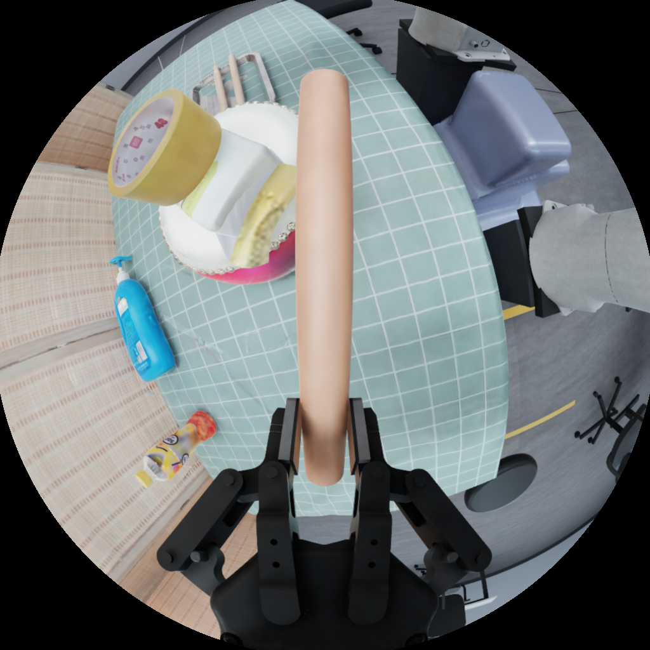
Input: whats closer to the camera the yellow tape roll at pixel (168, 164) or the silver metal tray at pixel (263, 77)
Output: the yellow tape roll
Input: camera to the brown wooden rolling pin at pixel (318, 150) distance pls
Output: 76 millimetres
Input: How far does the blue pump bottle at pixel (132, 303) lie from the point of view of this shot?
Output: 345 millimetres
